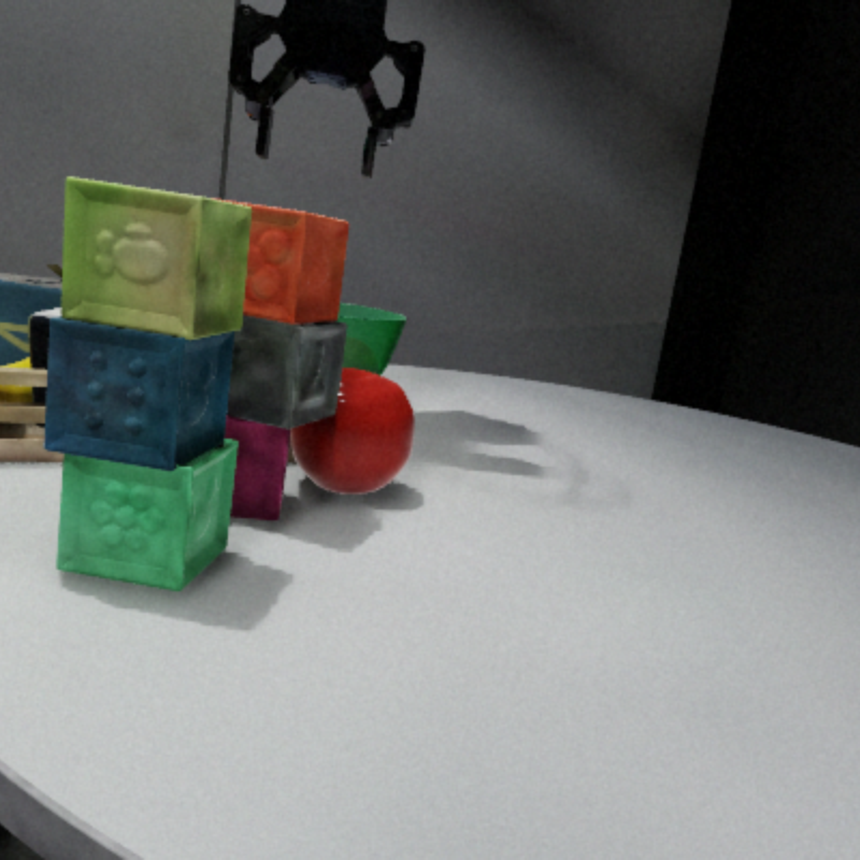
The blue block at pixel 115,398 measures 7.4 cm across.
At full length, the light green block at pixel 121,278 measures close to 7.4 cm.
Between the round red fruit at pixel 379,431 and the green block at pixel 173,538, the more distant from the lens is the round red fruit.
